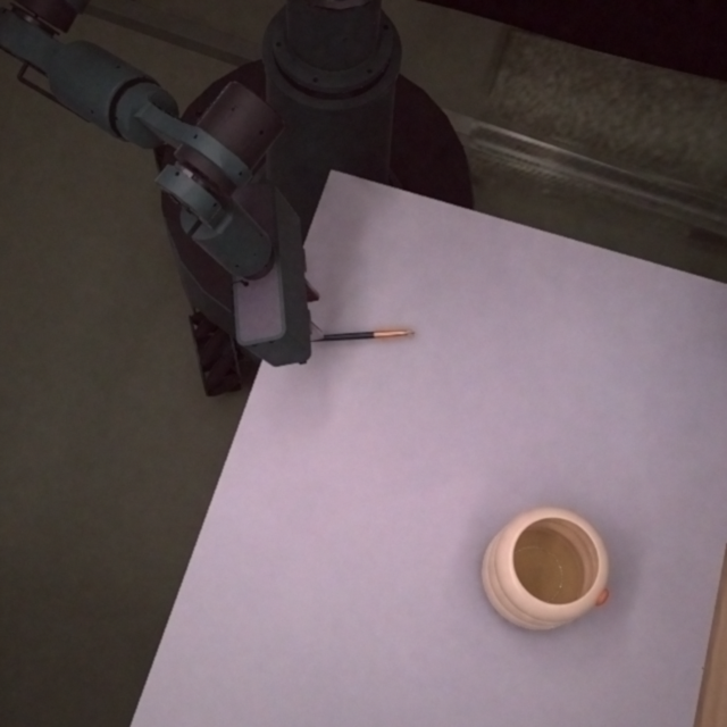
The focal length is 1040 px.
Operator: Am I right that the spot at pixel column 180, row 247 is closer to the camera than the thin dark rod at column 361, row 334, or not?
Robot: No
Operator: Could you figure out which of the spot at pixel column 317, row 231 and the spot at pixel column 168, row 704 is farther away? Reply in plain English.
Robot: The spot at pixel column 317, row 231 is further away.
Operator: Straight-line distance, the spot at pixel column 168, row 704 to the thin dark rod at column 361, row 334? Reply in plain English.
Robot: Just about 0.408 meters.
Operator: which is nearer, the spot at pixel column 595, row 507 or the spot at pixel column 152, row 108
Reply in plain English.
Robot: The nearer one is the spot at pixel column 152, row 108.
Operator: I want to know how far the spot at pixel column 595, row 507 is from the cream stacked ring pot at column 557, row 584. Reply in plain English.
Robot: Around 0.089 meters.
